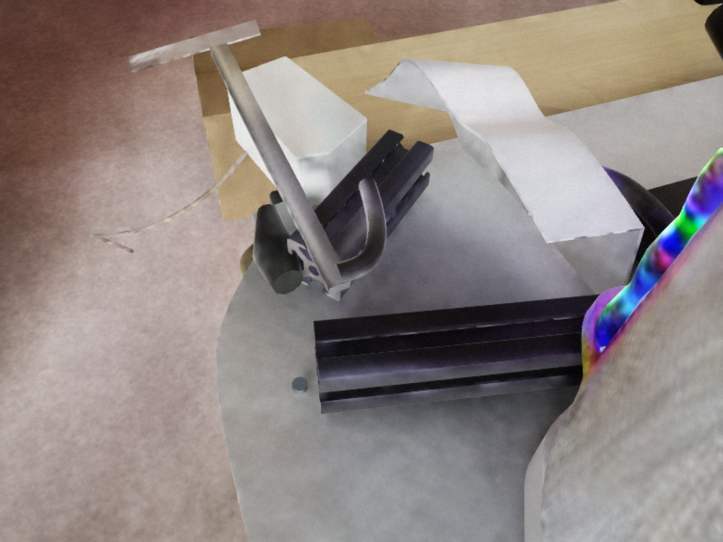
Next, the distance between the long grey rod at [233, 78] and the point at [520, 151]. Report lengths in centimeters. Number only.
=> 14.1
Next, the distance between the point at [601, 240] and the point at [138, 288]. Report lengths in centimeters. Number only.
=> 110.1
Next, the distance between the point at [615, 358] and the point at [41, 513]. Report lengths in centimeters. Number only.
=> 98.9
Next, the distance between the point at [528, 316] and the point at [147, 64]. Report lengths in centimeters. Number only.
=> 100.9
Compare the long grey rod at [233, 78] with the point at [41, 513]: which one is closer to the camera?
=> long grey rod at [233, 78]
From the camera's point of view, is the point at [520, 151] or the point at [615, 358] farther away?
=> point at [520, 151]
What's the z-distance of the point at [528, 316] from the camera, in centimeters? Number only.
=> 21.7
